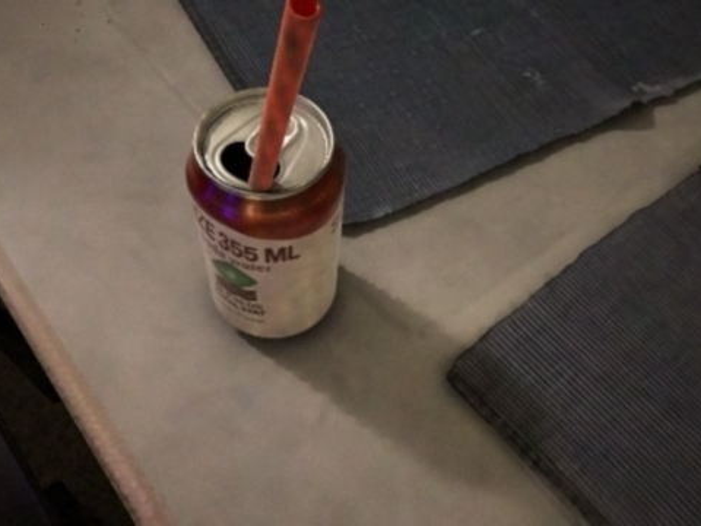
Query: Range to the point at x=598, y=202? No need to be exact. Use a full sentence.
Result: From where the picture was taken, the point at x=598, y=202 is about 16 in away.
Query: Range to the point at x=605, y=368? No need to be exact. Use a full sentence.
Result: From where the picture was taken, the point at x=605, y=368 is about 14 in away.
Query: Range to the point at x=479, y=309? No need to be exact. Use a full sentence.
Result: From where the picture was taken, the point at x=479, y=309 is about 15 in away.
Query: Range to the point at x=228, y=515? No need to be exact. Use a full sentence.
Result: From where the picture was taken, the point at x=228, y=515 is about 12 in away.
